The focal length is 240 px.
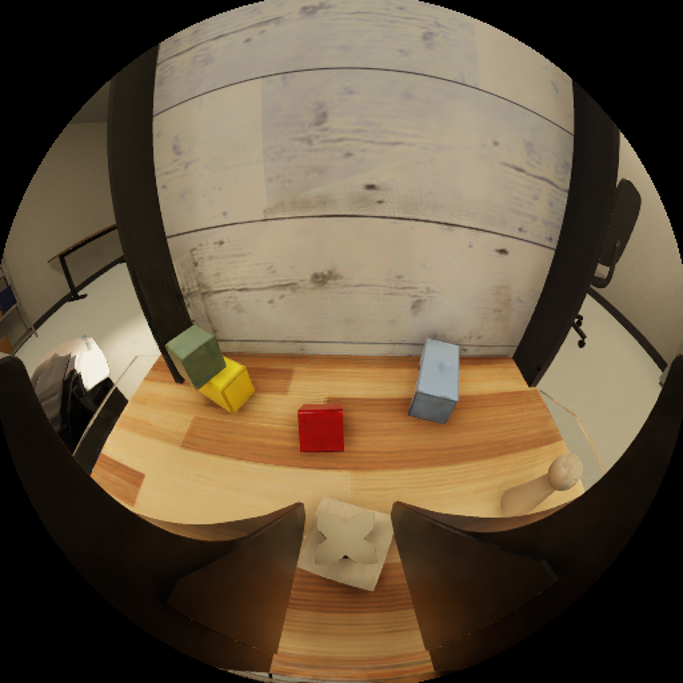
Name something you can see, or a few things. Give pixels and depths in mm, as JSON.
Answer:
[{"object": "bridge block", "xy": [430, 394], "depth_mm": 146}, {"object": "green block", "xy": [199, 347], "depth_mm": 136}, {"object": "yellow block", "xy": [235, 379], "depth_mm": 157}, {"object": "red triangular roof block", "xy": [330, 438], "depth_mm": 144}]

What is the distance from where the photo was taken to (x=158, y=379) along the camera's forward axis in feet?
0.62

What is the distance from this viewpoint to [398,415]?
16.7cm

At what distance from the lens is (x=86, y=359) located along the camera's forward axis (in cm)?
27.0

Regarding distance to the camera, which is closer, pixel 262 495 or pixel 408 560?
pixel 408 560

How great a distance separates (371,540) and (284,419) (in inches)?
4.01

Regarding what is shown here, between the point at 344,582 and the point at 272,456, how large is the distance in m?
0.09

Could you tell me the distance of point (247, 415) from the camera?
0.17 metres

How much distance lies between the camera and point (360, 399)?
0.18 metres

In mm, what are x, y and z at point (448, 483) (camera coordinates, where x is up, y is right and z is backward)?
(-89, 67, -123)

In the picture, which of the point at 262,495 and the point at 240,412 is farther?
the point at 240,412

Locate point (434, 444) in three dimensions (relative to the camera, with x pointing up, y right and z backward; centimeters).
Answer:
(-7.1, 6.3, -14.6)

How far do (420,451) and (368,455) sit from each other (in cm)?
3.5

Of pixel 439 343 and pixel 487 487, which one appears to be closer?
pixel 487 487

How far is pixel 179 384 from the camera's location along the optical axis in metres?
0.18

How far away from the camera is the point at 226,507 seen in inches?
4.32

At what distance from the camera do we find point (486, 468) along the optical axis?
127 mm

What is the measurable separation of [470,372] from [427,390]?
0.08 meters
